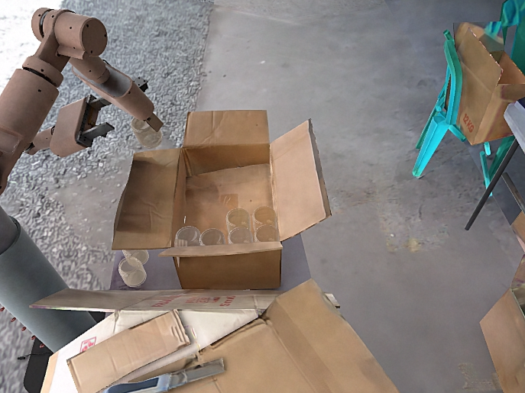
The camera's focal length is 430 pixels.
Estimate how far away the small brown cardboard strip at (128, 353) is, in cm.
81.8
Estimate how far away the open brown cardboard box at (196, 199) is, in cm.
109.9
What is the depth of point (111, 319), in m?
0.826
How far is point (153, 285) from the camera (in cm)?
117.7
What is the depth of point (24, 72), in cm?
65.1
